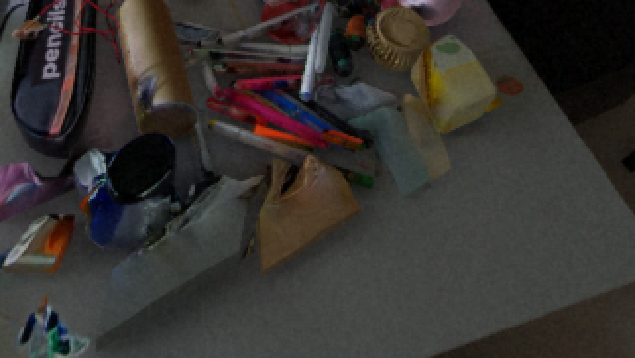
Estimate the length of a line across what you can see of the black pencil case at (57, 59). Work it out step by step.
Physical size: about 9.1 cm
Endpoints: (18, 53), (98, 67)
Size in the image = sqrt((98 - 18)^2 + (67 - 53)^2) = 81 px
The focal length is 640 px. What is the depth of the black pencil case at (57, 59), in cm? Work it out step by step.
Distance = focal length * physical size / size in the image = 640 * 9.1 / 81 = 71.9 cm
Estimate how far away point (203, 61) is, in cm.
76.4
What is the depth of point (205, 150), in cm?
70.5
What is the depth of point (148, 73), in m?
0.681
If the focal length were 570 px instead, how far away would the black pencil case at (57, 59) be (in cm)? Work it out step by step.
Distance = focal length * physical size / size in the image = 570 * 9.1 / 81 = 64.0 cm
